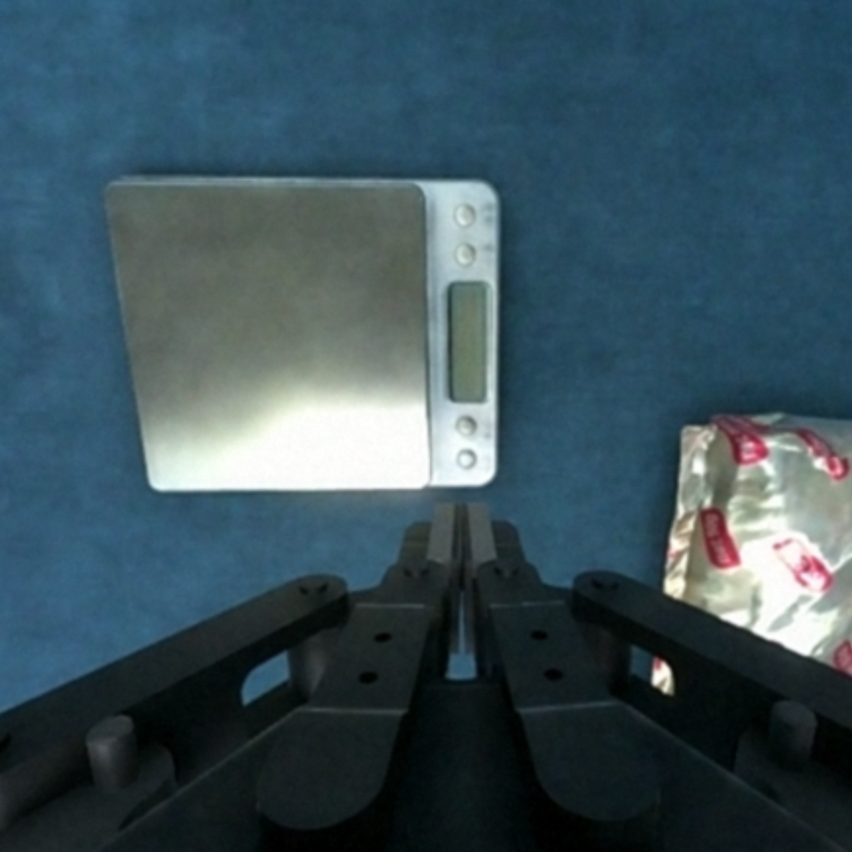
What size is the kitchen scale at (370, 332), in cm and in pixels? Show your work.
Real size ~ 12.0 cm
Edge pixels: (123, 333), (498, 333)
Apparent size = 498 - 123 = 375 px
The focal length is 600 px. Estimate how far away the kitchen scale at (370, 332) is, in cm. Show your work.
Distance from the camera = focal length * real size / apparent size = 600 * 12.0 / 375 = 19.2 cm
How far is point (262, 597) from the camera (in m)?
0.104
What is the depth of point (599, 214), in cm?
20.4
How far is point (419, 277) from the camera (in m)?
0.189
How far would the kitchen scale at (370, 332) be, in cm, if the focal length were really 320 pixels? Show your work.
Distance from the camera = focal length * real size / apparent size = 320 * 12.0 / 375 = 10.2 cm
